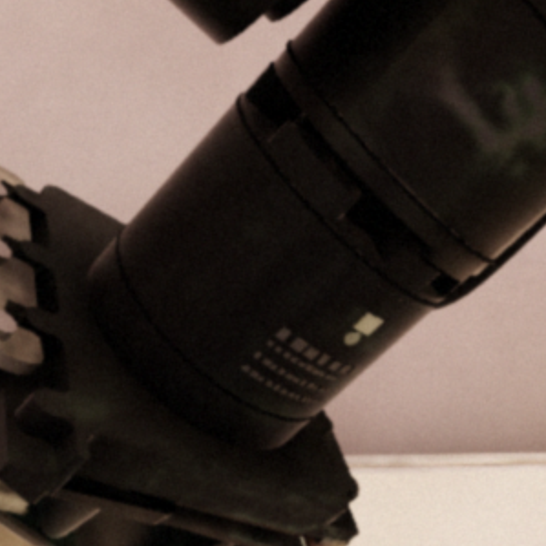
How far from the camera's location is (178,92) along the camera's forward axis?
47.3 centimetres

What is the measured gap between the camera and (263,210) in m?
0.132

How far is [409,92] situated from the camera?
12.2 cm

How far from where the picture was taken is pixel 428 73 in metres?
0.120

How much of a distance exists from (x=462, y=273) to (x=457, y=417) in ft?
1.562

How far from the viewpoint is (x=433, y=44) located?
0.393 ft

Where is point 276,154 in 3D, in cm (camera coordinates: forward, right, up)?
(13.2, 0.1, 2.0)

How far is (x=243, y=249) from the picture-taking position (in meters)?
0.134

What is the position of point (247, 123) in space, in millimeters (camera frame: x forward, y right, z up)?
(138, -4, 26)

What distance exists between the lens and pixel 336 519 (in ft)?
0.551

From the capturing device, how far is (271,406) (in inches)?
5.74

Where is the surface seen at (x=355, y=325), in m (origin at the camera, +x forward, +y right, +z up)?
(0.137, 0.015, -0.010)

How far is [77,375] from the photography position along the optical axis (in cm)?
13.3
